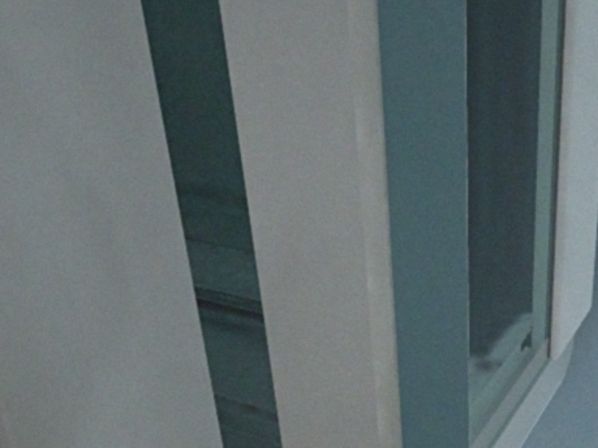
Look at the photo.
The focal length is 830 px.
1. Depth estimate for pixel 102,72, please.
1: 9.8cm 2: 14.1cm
1
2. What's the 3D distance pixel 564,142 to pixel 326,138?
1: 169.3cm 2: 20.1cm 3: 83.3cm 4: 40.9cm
2
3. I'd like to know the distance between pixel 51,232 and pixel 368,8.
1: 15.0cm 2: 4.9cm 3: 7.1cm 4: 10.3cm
2
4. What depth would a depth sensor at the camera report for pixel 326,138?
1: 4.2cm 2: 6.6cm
2
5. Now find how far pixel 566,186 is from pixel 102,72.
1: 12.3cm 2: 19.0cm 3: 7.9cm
2
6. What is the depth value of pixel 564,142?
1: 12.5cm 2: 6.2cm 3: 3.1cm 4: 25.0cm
4
